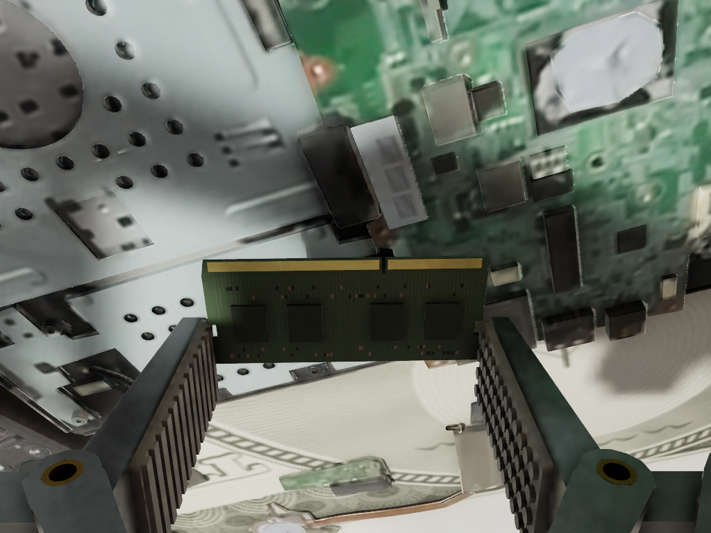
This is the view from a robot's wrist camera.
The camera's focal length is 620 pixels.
### I need the actual distance from the small green circuit board at column 362, row 479 to the green memory stick at column 346, row 301, not the on-screen one.
Going straight from the small green circuit board at column 362, row 479 to the green memory stick at column 346, row 301 covers 199 millimetres.

### Tell me the distance from the viewpoint to the small green circuit board at column 362, row 479.
The scene depth at the small green circuit board at column 362, row 479 is 320 millimetres.

### Measure pixel column 3, row 311 to pixel column 607, row 240, straight line.
As the crow flies, pixel column 3, row 311 to pixel column 607, row 240 is 186 millimetres.

